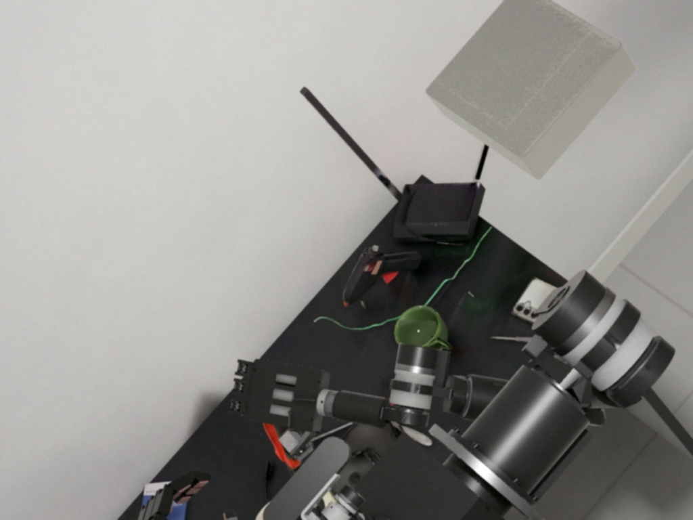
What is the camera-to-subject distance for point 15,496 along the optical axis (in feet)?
12.055

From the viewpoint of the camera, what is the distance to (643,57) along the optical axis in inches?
166.90

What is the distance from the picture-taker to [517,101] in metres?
1.542

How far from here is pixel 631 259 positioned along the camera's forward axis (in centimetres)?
457.3

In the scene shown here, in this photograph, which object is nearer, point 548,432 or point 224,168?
point 548,432

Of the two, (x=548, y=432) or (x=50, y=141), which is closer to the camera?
(x=548, y=432)

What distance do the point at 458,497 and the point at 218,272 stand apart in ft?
3.639

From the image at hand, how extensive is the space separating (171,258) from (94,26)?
1.866 feet

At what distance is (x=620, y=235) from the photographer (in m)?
4.534

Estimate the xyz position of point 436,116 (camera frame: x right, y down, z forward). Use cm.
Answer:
(18.3, -29.4, 389.1)

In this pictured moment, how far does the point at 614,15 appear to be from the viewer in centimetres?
409.5

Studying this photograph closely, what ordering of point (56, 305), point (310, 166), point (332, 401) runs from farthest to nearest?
point (310, 166) → point (56, 305) → point (332, 401)

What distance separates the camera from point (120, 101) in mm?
3333

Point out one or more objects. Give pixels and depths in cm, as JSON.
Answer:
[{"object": "black glue gun", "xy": [365, 271], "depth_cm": 374.4}, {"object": "black box", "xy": [419, 212], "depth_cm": 383.8}]

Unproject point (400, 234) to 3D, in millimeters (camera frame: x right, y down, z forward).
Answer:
(109, -51, 3847)

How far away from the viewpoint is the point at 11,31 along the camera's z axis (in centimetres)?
310.8

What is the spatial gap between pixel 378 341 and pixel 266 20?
0.711 metres

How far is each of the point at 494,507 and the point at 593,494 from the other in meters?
1.567
